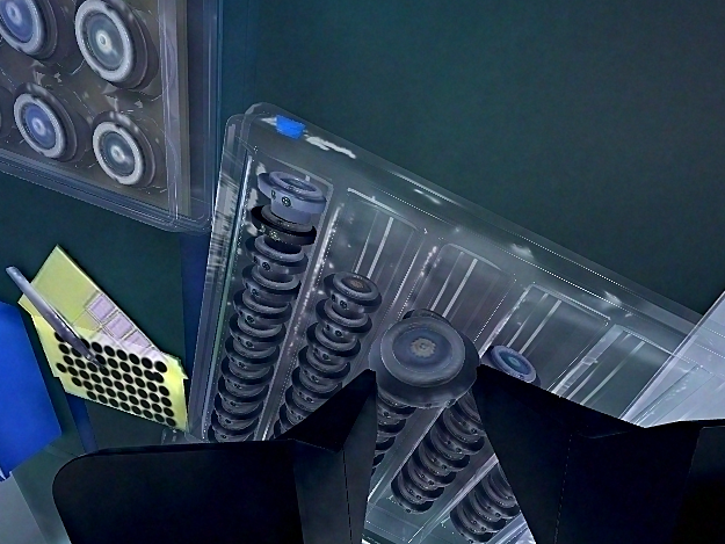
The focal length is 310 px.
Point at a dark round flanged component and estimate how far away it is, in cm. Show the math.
Location: (415, 348)
Edge pixels: (381, 333), (466, 393)
Apparent size = √((466 − 381)² + (393 − 333)²) = 104 px
Real size ≈ 3.6 cm
Depth = focal length × real size ÷ apparent size = 310 × 3.6 ÷ 104 = 10.7 cm
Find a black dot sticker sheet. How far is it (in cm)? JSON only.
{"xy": [153, 390], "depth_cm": 30.9}
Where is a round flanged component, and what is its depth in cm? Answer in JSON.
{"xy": [301, 200], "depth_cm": 16.2}
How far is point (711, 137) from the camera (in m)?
0.15
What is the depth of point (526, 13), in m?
0.14
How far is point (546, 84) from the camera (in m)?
0.15
